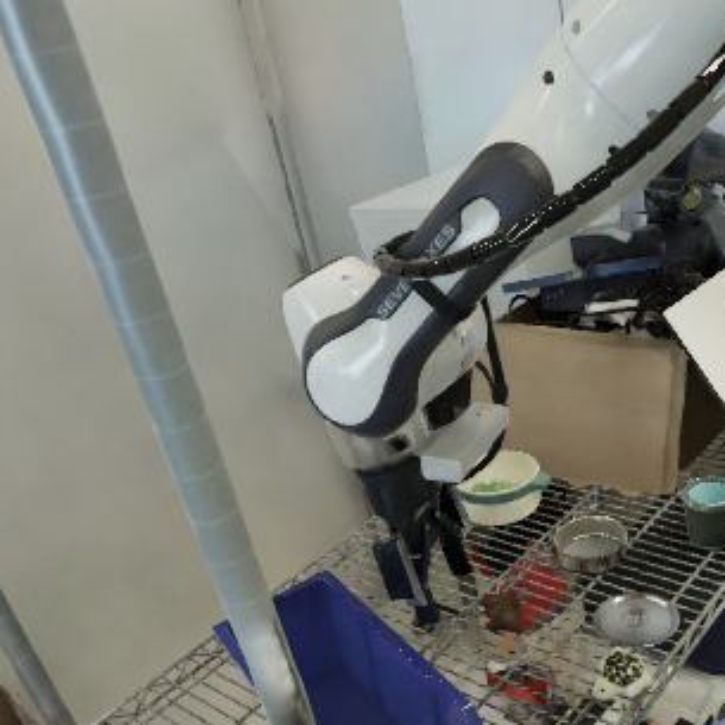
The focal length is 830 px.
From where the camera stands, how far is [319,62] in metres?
1.874

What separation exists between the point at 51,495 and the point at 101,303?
359mm

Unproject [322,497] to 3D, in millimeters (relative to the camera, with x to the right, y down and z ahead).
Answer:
(-93, 330, 2006)

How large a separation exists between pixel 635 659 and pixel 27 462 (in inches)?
45.10

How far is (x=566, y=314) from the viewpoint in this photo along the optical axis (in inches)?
53.75

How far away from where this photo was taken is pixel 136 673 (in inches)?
67.89

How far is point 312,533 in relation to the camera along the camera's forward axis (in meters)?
1.998

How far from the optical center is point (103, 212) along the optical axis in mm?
365

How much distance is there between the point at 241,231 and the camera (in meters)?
1.790

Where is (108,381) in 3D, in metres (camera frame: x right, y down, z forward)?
(-0.460, 0.047, 1.634)

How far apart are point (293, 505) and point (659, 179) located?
3.514 feet

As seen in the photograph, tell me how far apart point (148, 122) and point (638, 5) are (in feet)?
4.198

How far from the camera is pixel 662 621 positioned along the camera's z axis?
0.885 metres

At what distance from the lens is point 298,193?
73.50 inches
